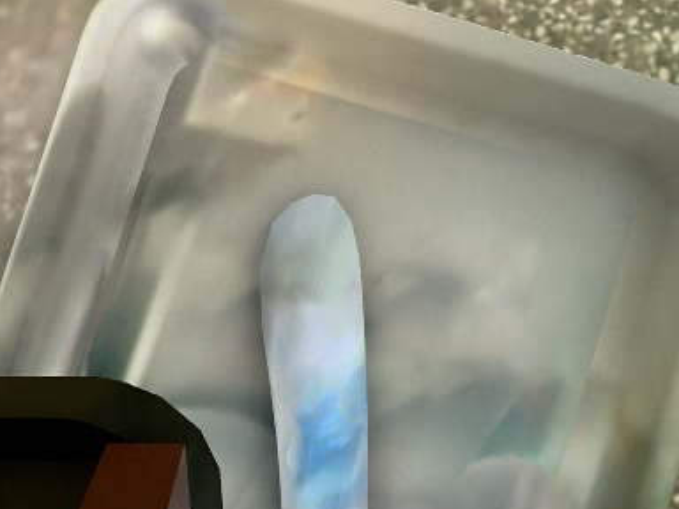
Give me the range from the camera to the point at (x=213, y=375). around 21.5cm
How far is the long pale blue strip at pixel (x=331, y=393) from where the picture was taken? around 20.1cm
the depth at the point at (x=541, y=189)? around 22.1cm
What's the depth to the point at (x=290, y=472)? around 20.2cm
